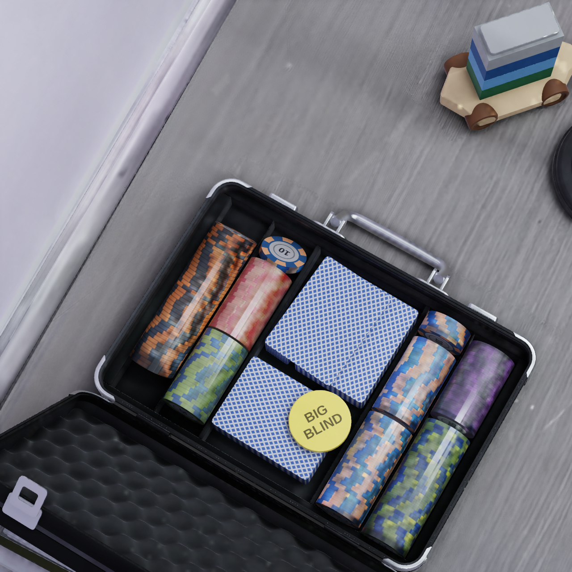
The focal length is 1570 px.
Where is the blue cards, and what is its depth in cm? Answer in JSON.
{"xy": [330, 307], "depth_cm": 125.9}
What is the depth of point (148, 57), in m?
1.35
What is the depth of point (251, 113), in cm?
134.1
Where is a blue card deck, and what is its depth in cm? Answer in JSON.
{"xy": [257, 387], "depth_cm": 124.3}
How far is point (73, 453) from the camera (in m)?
1.15
